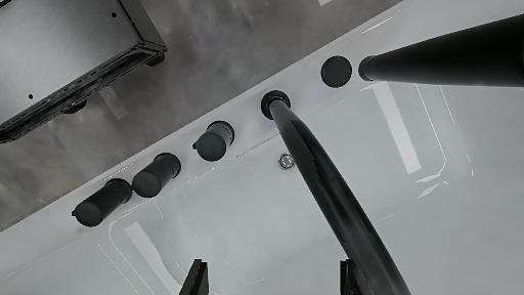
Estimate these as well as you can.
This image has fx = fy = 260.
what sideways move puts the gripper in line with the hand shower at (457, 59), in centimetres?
right: 8.6

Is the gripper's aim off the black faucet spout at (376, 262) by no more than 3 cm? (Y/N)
N

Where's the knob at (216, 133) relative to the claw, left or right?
left

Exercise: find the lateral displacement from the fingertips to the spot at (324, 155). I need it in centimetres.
right: 3.6

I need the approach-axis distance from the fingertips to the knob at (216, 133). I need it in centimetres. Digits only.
21.1

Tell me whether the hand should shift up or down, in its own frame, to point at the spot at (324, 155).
up

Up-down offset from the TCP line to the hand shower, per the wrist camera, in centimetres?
up: 11.0

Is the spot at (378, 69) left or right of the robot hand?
right

